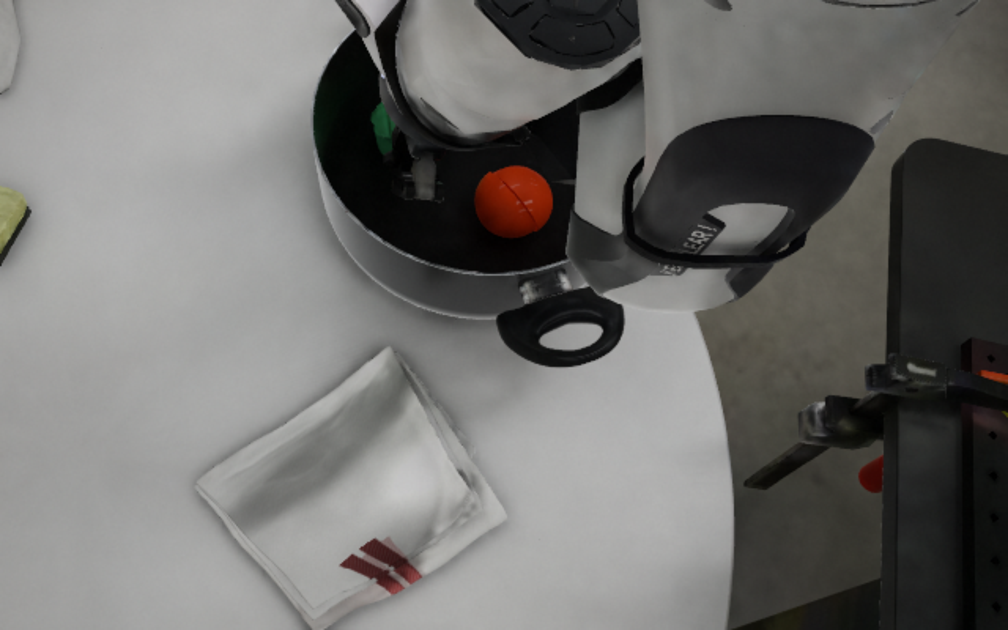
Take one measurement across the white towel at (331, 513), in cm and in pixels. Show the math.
Physical size: about 15.9 cm
Endpoints: (259, 563), (456, 427)
Size in the image = sqrt((456 - 259)^2 + (563 - 427)^2) = 239 px
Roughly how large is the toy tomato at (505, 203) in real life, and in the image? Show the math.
Physical size: about 5.8 cm
Endpoints: (475, 211), (551, 192)
Size in the image = sqrt((551 - 475)^2 + (211 - 192)^2) = 78 px
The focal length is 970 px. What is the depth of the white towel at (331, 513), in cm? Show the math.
Depth = focal length * physical size / size in the image = 970 * 15.9 / 239 = 64.5 cm
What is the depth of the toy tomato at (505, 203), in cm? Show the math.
Depth = focal length * physical size / size in the image = 970 * 5.8 / 78 = 72.1 cm
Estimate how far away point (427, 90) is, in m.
0.480
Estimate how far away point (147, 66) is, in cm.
79.6
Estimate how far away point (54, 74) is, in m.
0.785
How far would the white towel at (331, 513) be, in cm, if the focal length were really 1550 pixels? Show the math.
Depth = focal length * physical size / size in the image = 1550 * 15.9 / 239 = 103.1 cm
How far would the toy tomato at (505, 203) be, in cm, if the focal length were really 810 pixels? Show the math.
Depth = focal length * physical size / size in the image = 810 * 5.8 / 78 = 60.2 cm
